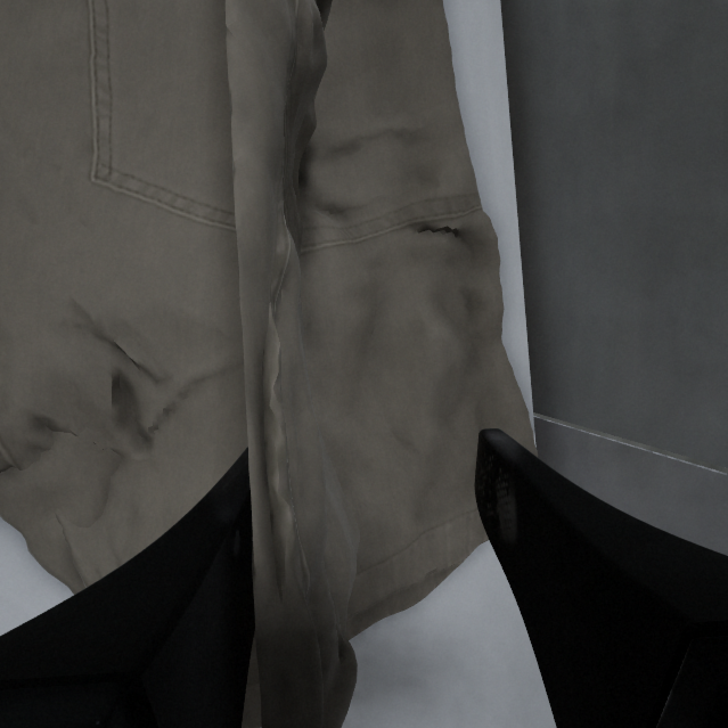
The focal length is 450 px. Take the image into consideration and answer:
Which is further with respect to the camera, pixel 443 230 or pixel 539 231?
pixel 539 231

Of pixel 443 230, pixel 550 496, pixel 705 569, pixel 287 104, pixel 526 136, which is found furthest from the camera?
pixel 526 136

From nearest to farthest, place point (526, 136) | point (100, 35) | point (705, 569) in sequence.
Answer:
point (705, 569) < point (100, 35) < point (526, 136)

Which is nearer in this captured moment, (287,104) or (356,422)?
(287,104)

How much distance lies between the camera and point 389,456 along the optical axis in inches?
9.22

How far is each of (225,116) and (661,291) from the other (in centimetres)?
19.6

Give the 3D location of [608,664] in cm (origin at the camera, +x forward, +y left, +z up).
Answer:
(6.2, -3.4, -4.2)

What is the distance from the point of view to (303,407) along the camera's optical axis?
0.094m

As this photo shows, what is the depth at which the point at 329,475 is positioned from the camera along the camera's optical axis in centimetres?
18.0

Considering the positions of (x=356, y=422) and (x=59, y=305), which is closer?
(x=59, y=305)

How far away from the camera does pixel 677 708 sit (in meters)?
0.049

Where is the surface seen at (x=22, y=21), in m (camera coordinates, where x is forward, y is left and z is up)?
(0.170, 0.129, 0.129)

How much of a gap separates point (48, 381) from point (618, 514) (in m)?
0.197

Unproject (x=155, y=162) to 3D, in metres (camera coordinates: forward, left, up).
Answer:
(0.174, 0.081, 0.078)

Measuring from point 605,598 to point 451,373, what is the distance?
6.88 inches

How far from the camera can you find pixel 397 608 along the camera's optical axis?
0.808 ft

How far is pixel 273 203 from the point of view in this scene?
0.092 meters

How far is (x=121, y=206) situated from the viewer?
0.573ft

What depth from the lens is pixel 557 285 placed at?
0.848 ft

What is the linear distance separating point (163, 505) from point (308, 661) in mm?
141

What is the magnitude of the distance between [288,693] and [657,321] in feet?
0.666

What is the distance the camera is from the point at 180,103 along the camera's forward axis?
0.570 feet
